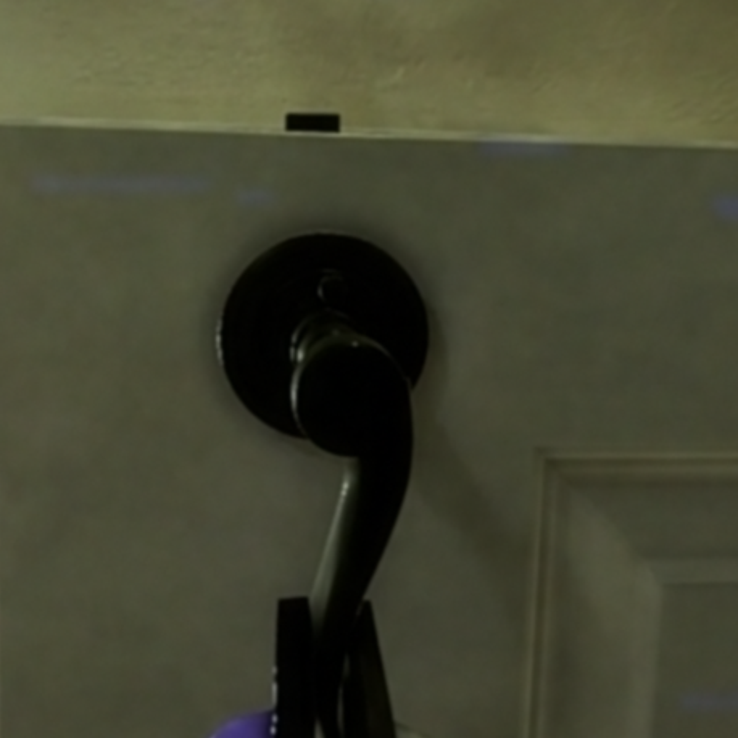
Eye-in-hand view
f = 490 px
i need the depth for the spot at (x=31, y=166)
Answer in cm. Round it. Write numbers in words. twelve centimetres
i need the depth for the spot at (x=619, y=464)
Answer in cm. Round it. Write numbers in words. twenty centimetres
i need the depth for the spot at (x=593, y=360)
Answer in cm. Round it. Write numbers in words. eighteen centimetres
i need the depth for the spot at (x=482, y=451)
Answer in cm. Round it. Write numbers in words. nineteen centimetres
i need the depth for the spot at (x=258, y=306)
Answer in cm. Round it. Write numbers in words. fifteen centimetres
